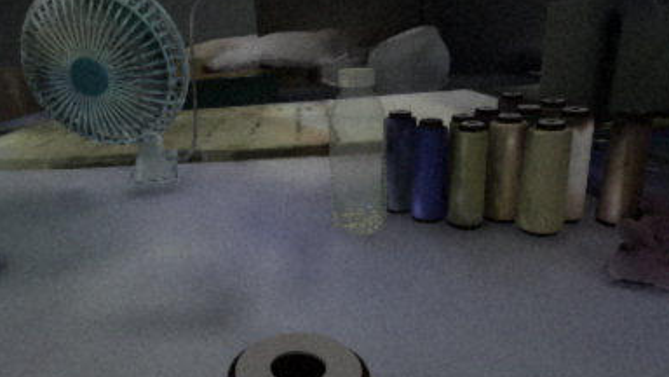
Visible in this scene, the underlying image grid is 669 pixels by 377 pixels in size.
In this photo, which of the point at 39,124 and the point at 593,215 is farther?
the point at 39,124

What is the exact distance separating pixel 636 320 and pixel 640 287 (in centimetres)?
5.8

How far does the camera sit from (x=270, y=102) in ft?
5.01

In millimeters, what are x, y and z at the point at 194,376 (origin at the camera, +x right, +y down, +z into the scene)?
(-102, 135, 318)

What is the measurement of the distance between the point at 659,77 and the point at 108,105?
0.97m

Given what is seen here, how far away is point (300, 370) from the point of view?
0.301 ft

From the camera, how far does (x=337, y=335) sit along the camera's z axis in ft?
1.20

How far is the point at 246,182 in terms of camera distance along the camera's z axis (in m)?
0.75

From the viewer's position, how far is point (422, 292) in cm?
42.6

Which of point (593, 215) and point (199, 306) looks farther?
point (593, 215)

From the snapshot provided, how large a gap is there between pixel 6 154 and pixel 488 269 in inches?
38.61

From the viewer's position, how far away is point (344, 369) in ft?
0.28

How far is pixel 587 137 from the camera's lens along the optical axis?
1.748ft

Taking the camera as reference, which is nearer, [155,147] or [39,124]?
[155,147]

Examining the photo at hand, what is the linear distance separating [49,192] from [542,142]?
736 mm

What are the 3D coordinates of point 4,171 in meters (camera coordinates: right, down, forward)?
(-0.687, -0.035, 0.870)

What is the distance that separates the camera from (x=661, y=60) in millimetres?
932

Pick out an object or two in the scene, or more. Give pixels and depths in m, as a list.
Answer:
- olive-yellow thread cone (554, 150): 0.500 m
- white desk fan (101, 60): 0.553 m
- blue thread cone (432, 187): 0.557 m
- clear plastic bottle (359, 206): 0.525 m
- brown thread cone (628, 147): 0.523 m
